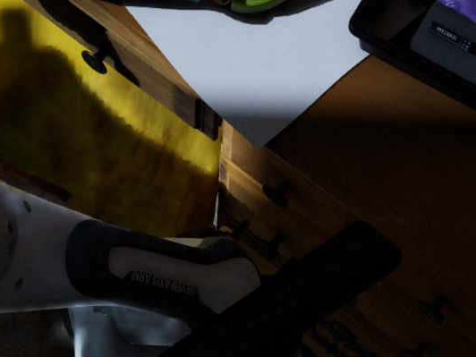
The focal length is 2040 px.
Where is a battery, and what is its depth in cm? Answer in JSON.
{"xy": [448, 38], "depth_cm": 188.5}
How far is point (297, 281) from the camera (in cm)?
127.3
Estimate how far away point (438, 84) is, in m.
1.861
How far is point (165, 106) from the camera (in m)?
2.016
